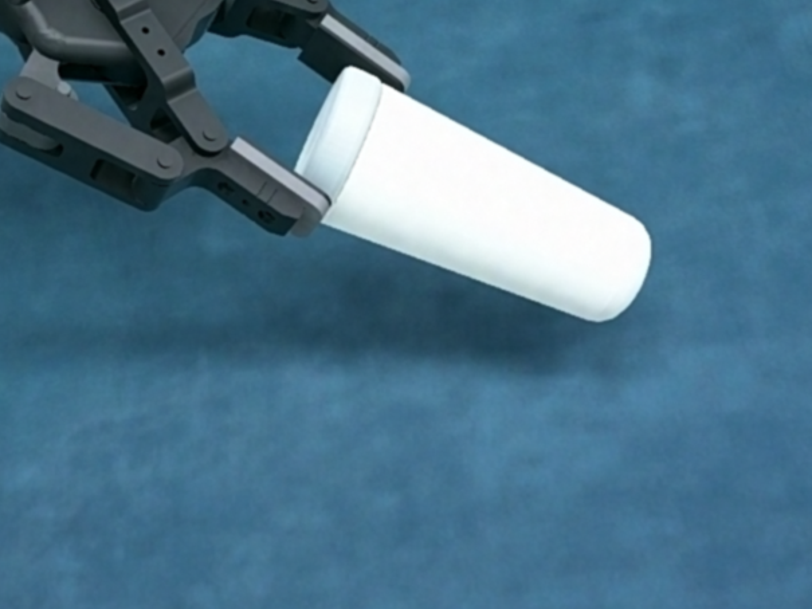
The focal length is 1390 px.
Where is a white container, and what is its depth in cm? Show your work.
Position in the image: (408, 162)
Endpoints: (357, 155), (642, 282)
Apparent span = √((642 − 357)² + (282 − 155)²) = 312 px
Physical span ≈ 10.6 cm
Depth = focal length × physical span / apparent span = 1390 × 10.6 / 312 = 47.2 cm
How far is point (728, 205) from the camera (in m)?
0.56
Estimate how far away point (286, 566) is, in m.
0.47
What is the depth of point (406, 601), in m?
0.46
